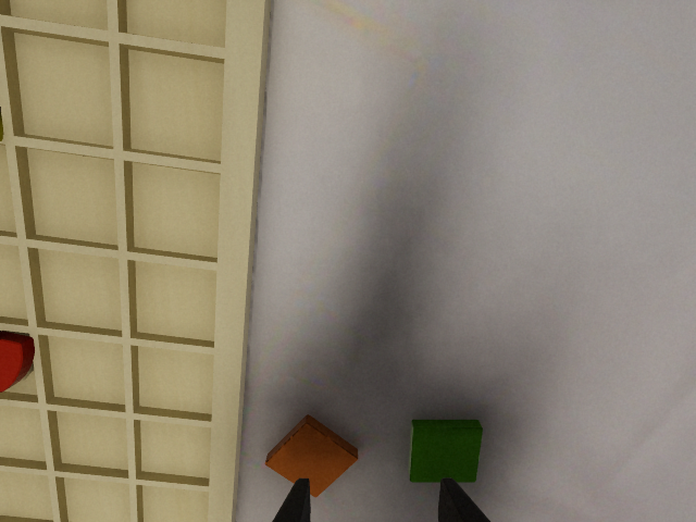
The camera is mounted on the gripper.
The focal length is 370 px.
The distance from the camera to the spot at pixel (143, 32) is 0.097 metres.
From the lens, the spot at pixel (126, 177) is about 0.106 metres away.
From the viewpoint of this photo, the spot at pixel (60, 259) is 0.115 metres away.
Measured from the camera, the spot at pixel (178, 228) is 0.112 metres away.
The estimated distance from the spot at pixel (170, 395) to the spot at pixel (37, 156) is 0.085 metres.
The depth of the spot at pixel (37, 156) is 0.106 metres.
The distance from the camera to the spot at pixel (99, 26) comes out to 0.096 metres.
